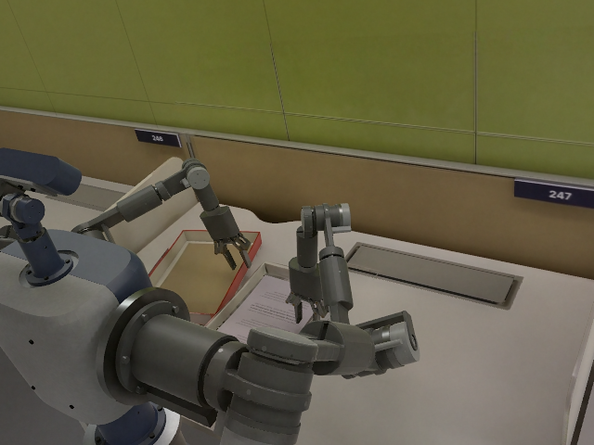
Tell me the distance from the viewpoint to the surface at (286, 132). 1.89 meters
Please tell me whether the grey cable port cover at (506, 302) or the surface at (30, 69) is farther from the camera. the surface at (30, 69)
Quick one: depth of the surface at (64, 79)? 2.36 meters
